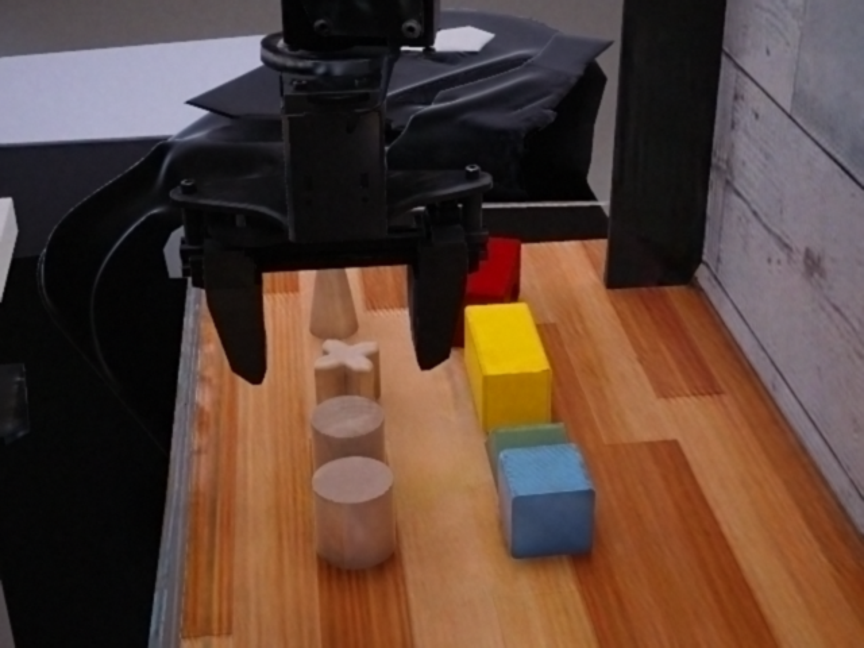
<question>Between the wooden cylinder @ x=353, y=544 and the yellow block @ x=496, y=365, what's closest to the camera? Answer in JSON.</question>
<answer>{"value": "wooden cylinder"}</answer>
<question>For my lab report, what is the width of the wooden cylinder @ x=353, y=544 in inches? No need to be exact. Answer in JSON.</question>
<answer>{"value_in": 1}</answer>
